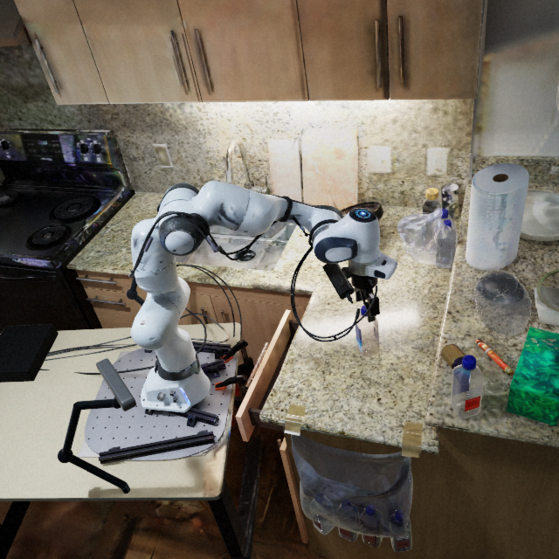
The range from the camera to the spot at pixel (416, 350) is 6 ft.
The range from the camera to the white tub at pixel (543, 312) is 5 ft.
The range from the camera to the spot at pixel (431, 442) is 5 ft.
The range from the camera to the board at pixel (286, 165) is 8 ft.
The range from the camera to the spot at pixel (334, 354) is 6 ft.
The range from the camera to the spot at pixel (517, 196) is 5 ft.
In camera coordinates, the spot at pixel (163, 401) has a depth of 6 ft.
